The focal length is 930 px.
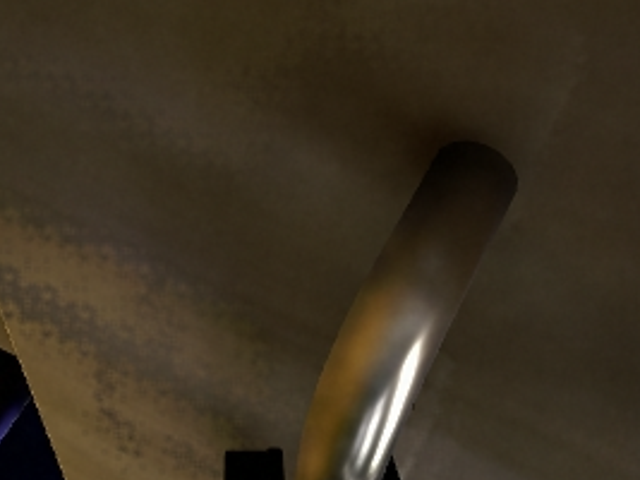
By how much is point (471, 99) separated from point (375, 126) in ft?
0.035

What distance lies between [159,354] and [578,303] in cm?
7.5

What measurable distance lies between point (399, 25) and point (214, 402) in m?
0.088

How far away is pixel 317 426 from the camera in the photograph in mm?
77

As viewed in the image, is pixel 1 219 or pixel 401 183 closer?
pixel 401 183

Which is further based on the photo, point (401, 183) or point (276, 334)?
point (276, 334)

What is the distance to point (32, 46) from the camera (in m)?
0.103

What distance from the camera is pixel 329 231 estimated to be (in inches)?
4.07

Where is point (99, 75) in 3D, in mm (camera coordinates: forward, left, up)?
(102, 24, 18)

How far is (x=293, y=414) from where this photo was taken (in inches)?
5.55

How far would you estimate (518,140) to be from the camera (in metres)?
0.082

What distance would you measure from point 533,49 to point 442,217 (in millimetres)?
15

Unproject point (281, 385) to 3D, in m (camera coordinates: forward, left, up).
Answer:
(0.136, 0.006, -0.021)

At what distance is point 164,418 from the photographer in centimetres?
16.7

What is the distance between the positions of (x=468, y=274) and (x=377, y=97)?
19 mm

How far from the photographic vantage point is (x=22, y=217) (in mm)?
134

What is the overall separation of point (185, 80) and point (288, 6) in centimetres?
1.8

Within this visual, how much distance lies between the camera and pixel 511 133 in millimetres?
82

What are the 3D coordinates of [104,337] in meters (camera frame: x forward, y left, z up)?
(0.153, 0.036, -0.016)

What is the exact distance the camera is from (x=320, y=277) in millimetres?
111
